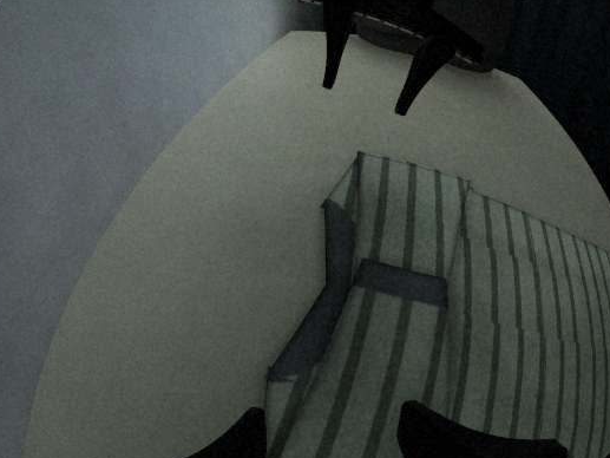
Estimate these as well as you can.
Operator: between the spot at pixel (356, 364) and the spot at pixel (435, 280) which is further from camera
Robot: the spot at pixel (435, 280)
Operator: Can you tell me whether the spot at pixel (254, 442) or the spot at pixel (509, 257) is closer to the camera?
Robot: the spot at pixel (254, 442)
Operator: How far is the spot at pixel (572, 116) located from the spot at pixel (254, 442)? Round it.
Robot: roughly 182cm
Operator: From the viewpoint of this shot, is the spot at pixel (448, 280) under 7cm away?
Robot: no
